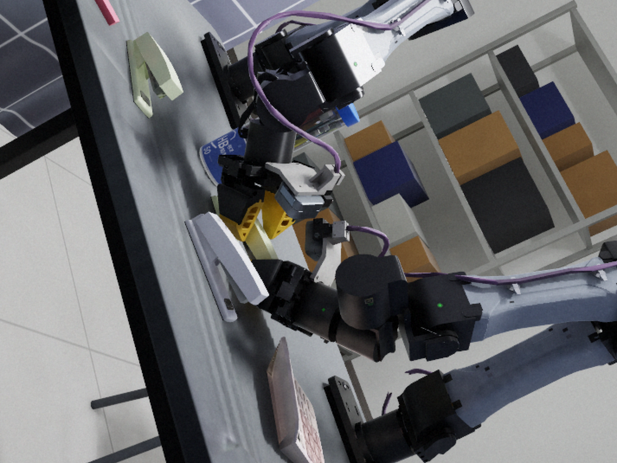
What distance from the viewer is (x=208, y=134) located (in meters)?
1.23

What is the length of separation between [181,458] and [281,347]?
198 millimetres

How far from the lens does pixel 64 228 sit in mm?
2367

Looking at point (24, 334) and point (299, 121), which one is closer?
point (299, 121)

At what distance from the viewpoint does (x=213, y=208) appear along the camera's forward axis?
3.582 ft

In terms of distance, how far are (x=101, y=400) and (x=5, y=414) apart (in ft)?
1.12

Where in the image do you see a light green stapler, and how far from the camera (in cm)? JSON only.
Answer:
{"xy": [141, 63], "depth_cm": 103.3}

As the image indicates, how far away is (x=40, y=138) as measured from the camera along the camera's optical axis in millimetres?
1613

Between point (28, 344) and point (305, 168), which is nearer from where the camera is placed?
point (305, 168)

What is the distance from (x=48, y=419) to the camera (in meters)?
1.89

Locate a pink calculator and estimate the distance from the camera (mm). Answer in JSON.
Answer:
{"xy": [310, 452], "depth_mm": 955}

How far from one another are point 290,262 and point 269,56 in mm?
488

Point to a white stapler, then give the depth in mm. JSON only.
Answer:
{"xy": [242, 274], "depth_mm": 943}

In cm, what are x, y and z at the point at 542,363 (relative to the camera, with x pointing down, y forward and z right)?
(15.8, 107.0, 27.9)

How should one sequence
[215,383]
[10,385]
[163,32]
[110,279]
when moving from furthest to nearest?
[110,279] → [10,385] → [163,32] → [215,383]

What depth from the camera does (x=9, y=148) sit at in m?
1.63

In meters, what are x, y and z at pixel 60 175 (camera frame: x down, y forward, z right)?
(-0.162, 2.487, -0.714)

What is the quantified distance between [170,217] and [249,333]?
0.562 feet

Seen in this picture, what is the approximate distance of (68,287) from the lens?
224.1 cm

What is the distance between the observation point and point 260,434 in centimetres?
89.5
